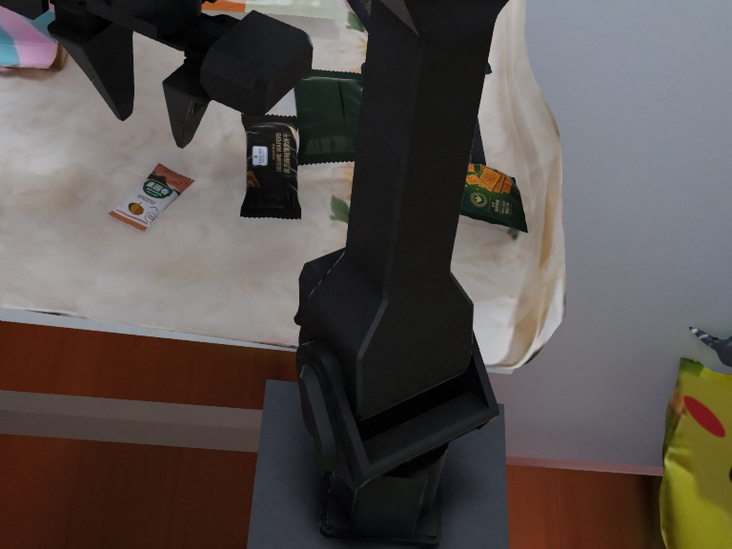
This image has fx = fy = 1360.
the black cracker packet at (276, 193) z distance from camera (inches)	34.5
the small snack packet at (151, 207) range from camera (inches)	33.8
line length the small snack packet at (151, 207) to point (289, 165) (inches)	3.8
